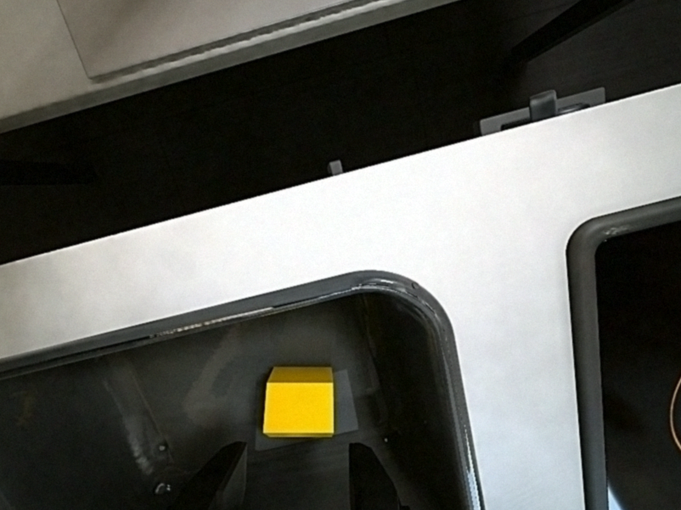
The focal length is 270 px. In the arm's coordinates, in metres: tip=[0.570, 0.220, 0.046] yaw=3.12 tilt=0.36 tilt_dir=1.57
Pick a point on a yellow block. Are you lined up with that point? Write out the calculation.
Yellow block: pixel (307, 388)
Spot straight below the gripper: (300, 433)
Offset right in the picture ≈ 0.004 m
Offset up in the picture ≈ 0.019 m
Picture right, in the arm's axes = (cos(yaw), sin(yaw)) = (cos(3.12), sin(3.12)) = (-1.000, 0.022)
Picture up, in the arm's axes = (-sin(yaw), cos(yaw)) = (-0.022, -1.000)
Move = offset right × picture right + offset up × picture up = 0.004 × (-1.000, 0.022) + 0.019 × (-0.022, -1.000) = (-0.004, -0.019) m
New position = tip + move = (0.570, 0.220) + (-0.004, -0.019) = (0.566, 0.201) m
Length of the move = √((-0.004)² + (-0.019)²) = 0.019 m
Lined up (within 0.02 m)? 0.019 < 0.02, so yes
